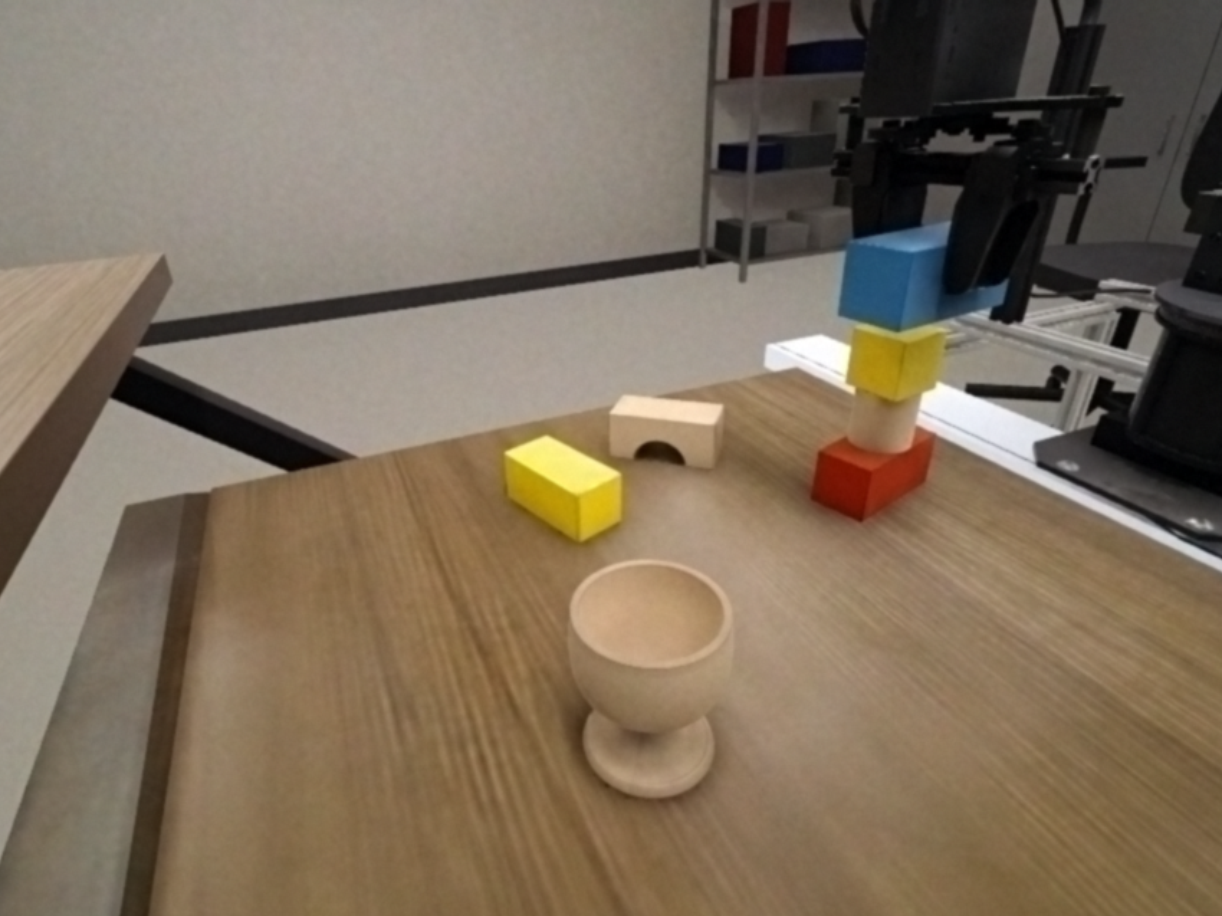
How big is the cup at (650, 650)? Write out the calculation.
Real span: about 7.2 cm
Edges: (650, 559), (650, 799)
Apparent span = 799 - 559 = 240 px
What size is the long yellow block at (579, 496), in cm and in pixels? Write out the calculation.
Real span: about 6.9 cm
Edges: (504, 458), (621, 518)
Apparent span = sqrt((621 - 504)^2 + (518 - 458)^2) = 131 px
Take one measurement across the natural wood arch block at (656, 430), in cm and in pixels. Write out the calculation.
Real span: about 6.4 cm
Edges: (609, 426), (721, 437)
Apparent span = sqrt((721 - 609)^2 + (437 - 426)^2) = 113 px
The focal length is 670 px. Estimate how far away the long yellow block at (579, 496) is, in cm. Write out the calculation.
Distance from the camera = focal length * real span / apparent span = 670 * 6.9 / 131 = 35.3 cm
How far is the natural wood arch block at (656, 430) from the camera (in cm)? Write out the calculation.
Distance from the camera = focal length * real span / apparent span = 670 * 6.4 / 113 = 37.9 cm
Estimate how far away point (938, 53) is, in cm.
21.0
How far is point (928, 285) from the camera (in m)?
0.25
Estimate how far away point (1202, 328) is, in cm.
33.0
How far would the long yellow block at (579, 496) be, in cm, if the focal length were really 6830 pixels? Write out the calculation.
Distance from the camera = focal length * real span / apparent span = 6830 * 6.9 / 131 = 359.7 cm
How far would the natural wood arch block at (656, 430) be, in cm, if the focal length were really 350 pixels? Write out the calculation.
Distance from the camera = focal length * real span / apparent span = 350 * 6.4 / 113 = 19.8 cm
